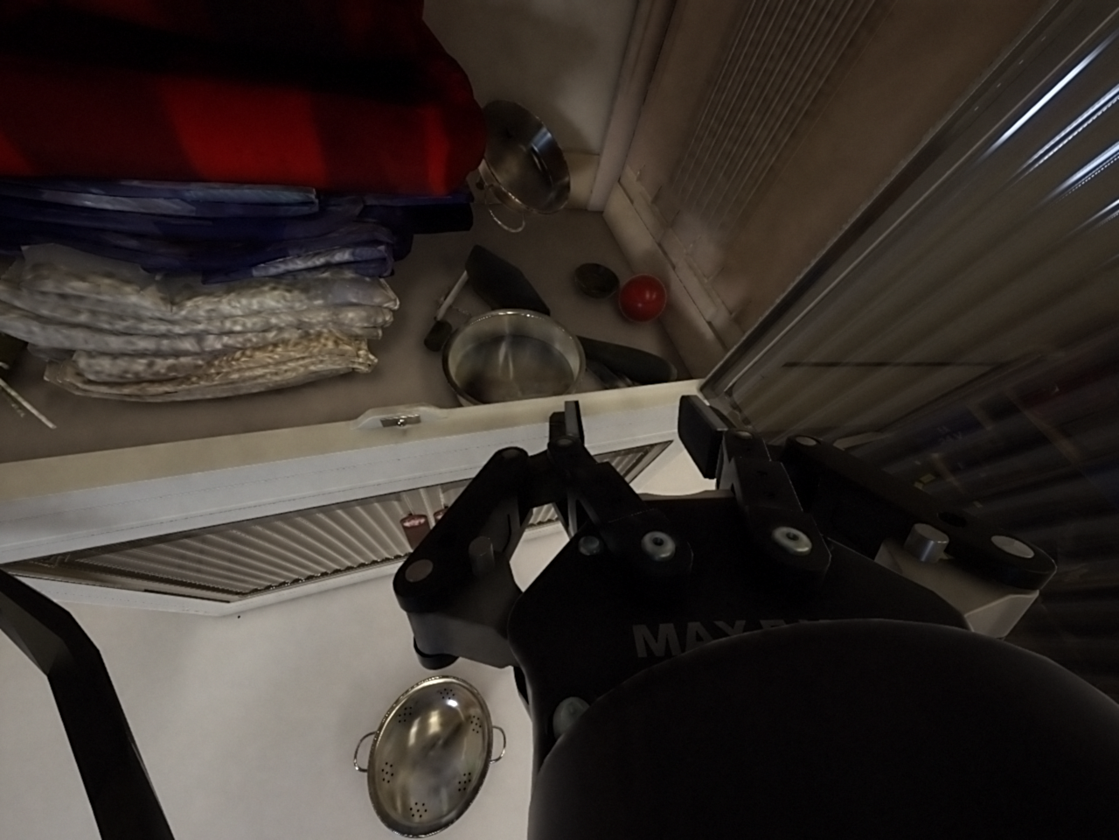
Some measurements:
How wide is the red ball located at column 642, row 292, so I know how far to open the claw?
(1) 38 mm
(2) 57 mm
(1) 38 mm
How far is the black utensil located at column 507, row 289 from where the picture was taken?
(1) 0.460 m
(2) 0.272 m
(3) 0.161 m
(2) 0.272 m
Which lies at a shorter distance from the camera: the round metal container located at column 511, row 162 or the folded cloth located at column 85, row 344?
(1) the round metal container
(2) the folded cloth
(2) the folded cloth
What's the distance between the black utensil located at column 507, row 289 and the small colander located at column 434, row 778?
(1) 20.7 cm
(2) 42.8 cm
(2) 42.8 cm
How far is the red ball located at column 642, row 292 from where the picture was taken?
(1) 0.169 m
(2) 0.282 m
(2) 0.282 m
